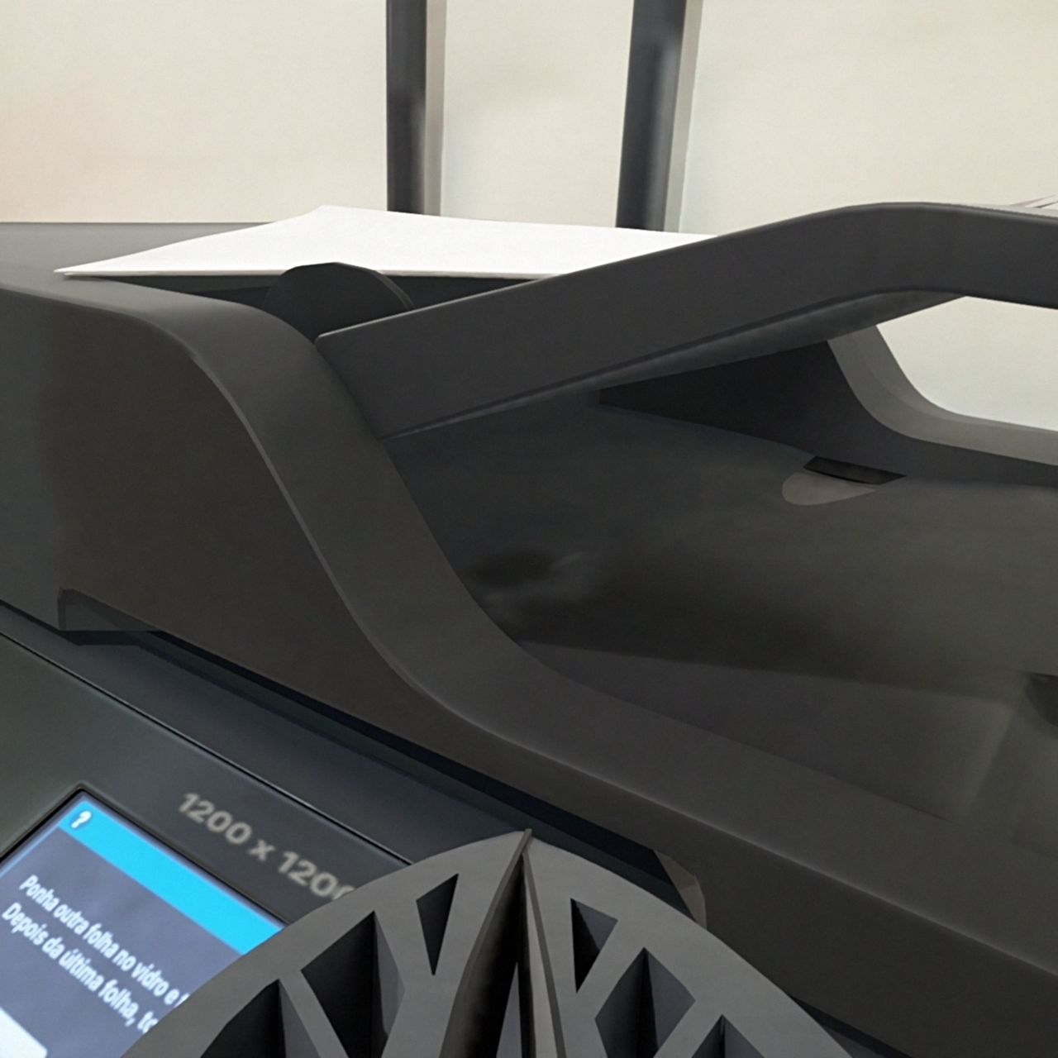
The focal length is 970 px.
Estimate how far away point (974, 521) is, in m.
0.30
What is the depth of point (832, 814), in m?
0.13
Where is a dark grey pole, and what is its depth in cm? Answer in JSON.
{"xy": [645, 72], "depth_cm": 54.8}
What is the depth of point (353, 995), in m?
0.09
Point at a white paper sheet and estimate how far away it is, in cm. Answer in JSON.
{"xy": [329, 225], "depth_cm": 39.6}
